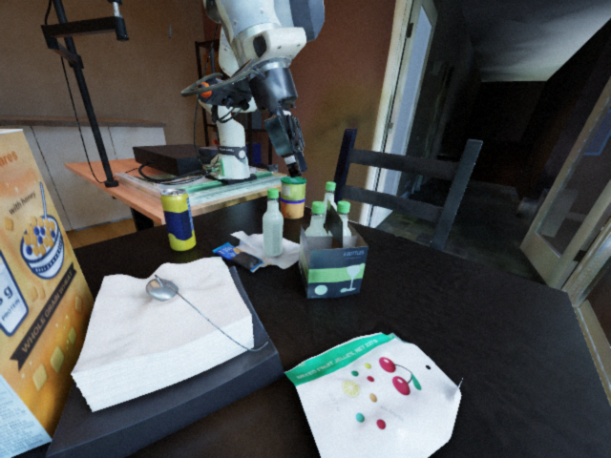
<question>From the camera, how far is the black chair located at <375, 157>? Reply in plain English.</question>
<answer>78.7 centimeters or so.</answer>
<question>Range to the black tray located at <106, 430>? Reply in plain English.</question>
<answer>The camera is 22.2 centimeters from the black tray located at <106, 430>.</answer>
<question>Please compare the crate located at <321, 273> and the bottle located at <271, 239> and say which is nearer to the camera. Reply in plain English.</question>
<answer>The crate is closer to the camera.</answer>
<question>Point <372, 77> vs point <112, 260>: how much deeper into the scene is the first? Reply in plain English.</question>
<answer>That's about 141.2 centimeters.</answer>
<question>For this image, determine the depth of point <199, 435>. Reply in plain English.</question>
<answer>Its depth is about 25.4 centimeters.</answer>
